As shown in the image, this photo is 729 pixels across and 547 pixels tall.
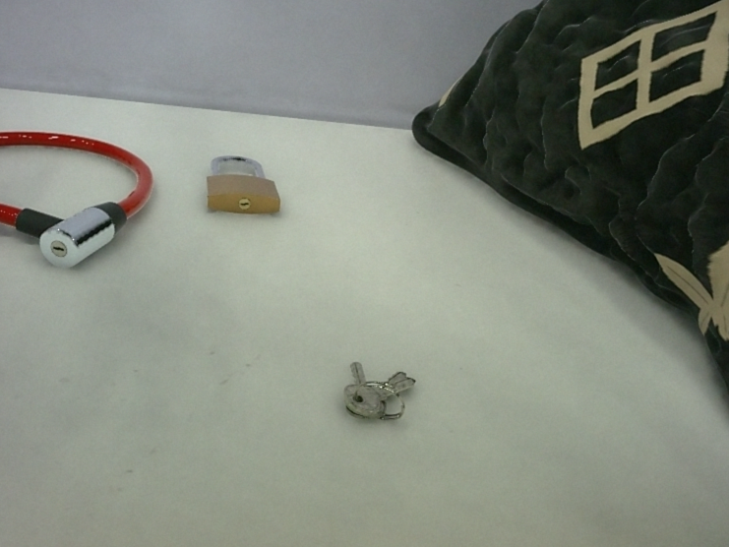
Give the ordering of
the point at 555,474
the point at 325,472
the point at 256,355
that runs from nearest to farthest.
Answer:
the point at 325,472
the point at 555,474
the point at 256,355

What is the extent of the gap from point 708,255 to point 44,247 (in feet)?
1.320

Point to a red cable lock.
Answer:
(60, 233)

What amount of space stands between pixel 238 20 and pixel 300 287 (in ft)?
1.551

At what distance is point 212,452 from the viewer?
10.28 inches

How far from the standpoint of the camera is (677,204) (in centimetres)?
40.9

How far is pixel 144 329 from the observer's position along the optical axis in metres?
0.332

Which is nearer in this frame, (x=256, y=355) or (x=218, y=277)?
(x=256, y=355)

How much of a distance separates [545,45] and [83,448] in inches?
20.00

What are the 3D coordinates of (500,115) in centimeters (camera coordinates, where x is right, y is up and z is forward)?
(13.2, 15.3, 59.6)

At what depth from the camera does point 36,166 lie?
0.514 metres

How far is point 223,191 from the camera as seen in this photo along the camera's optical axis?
486 millimetres

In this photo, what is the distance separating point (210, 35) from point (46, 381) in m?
0.566

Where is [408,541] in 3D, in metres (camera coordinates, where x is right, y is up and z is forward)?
(0.017, -0.103, 0.236)

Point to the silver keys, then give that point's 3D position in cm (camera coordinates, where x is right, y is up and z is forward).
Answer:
(371, 406), at (0.3, -6.3, 29.2)

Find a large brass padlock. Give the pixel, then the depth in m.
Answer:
[254,201], 0.490 m

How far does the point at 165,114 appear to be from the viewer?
0.722m

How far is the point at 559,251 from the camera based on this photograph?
20.96 inches

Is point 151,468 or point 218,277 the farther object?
point 218,277

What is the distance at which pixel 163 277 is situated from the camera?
38.4 centimetres
